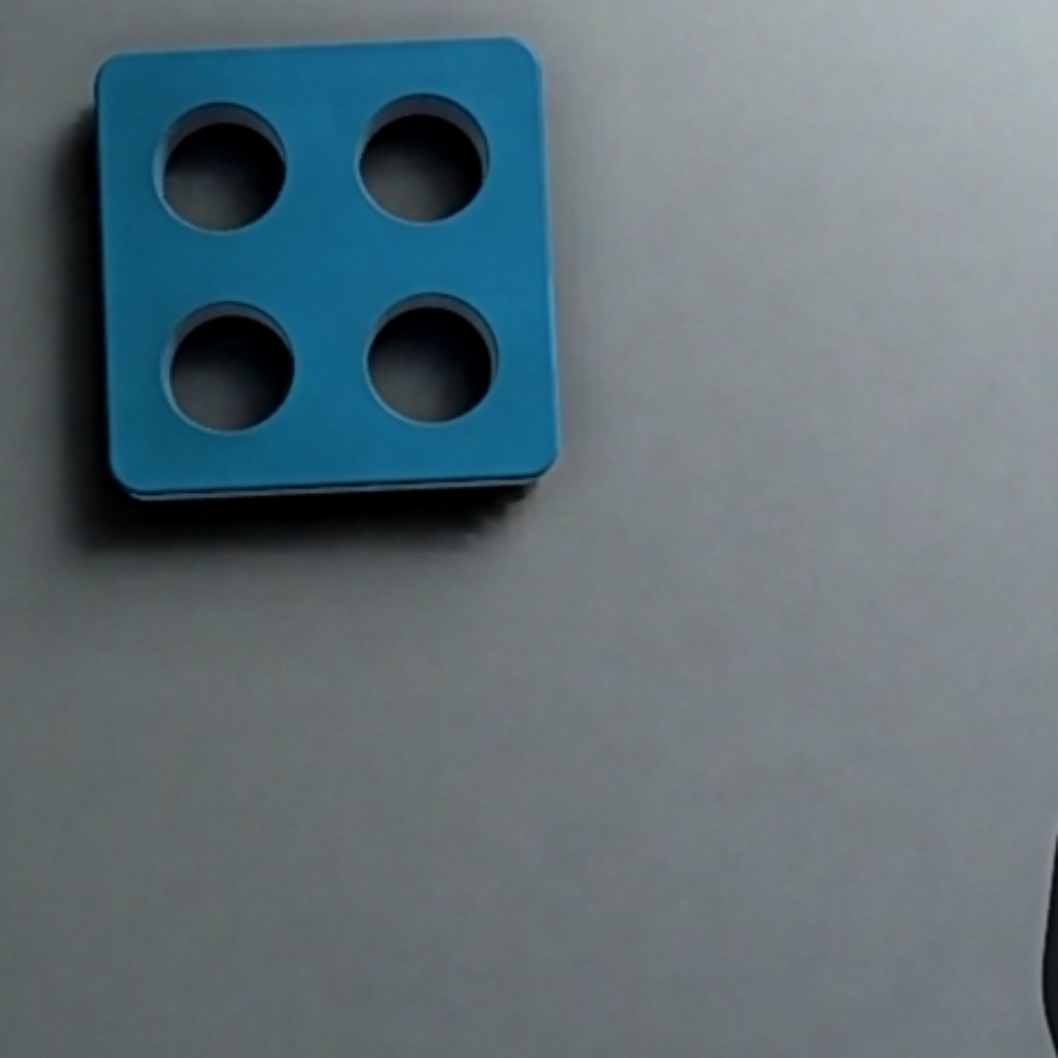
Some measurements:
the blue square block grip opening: 1.7 inches
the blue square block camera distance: 9.2 inches
